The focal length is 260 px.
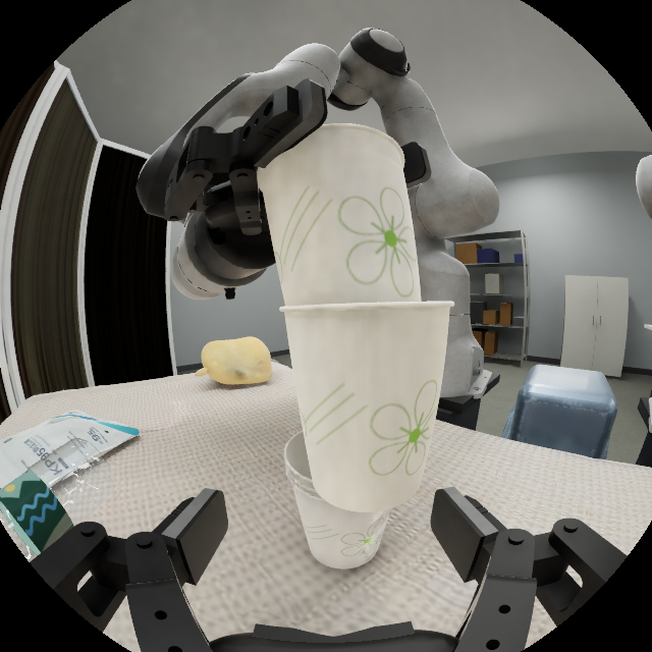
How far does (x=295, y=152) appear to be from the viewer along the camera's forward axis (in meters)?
0.080

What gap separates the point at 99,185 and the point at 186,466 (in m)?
1.305

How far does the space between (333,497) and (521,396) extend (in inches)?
17.45

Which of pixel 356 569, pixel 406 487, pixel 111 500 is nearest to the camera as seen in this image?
pixel 406 487

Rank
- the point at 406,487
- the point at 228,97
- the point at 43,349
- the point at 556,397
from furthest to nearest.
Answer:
the point at 43,349
the point at 556,397
the point at 228,97
the point at 406,487

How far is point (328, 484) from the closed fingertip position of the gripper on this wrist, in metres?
0.013

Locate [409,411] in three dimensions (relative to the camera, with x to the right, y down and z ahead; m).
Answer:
(0.027, 0.028, 0.079)

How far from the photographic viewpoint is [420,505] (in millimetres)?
184

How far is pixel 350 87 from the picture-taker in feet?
1.135

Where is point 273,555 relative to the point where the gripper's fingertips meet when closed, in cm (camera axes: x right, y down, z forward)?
(-4.0, 9.3, 4.7)

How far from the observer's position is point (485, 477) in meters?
0.202

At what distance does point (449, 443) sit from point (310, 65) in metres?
0.574

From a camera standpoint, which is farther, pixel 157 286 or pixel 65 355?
pixel 157 286

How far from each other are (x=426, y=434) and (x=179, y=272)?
276 millimetres

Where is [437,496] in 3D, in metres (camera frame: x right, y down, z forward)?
(0.044, 0.068, 0.082)

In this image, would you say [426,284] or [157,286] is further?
[157,286]

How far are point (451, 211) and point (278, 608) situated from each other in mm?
486

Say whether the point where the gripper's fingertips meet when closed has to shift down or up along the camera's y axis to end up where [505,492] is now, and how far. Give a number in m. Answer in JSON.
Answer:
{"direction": "down", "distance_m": 0.083}

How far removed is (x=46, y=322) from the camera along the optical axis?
508 mm

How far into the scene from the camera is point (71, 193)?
58.2 centimetres

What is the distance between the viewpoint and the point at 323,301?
0.083m

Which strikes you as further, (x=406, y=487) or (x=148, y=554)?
(x=406, y=487)

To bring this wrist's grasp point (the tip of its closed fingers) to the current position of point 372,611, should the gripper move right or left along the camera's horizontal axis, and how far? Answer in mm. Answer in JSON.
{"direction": "right", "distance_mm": 26}

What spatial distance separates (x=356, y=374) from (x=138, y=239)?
1.420 meters

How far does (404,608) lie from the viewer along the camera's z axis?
8.6cm

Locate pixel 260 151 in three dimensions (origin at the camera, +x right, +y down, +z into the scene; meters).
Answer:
(-0.026, -0.069, 0.085)

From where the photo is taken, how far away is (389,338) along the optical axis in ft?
0.242
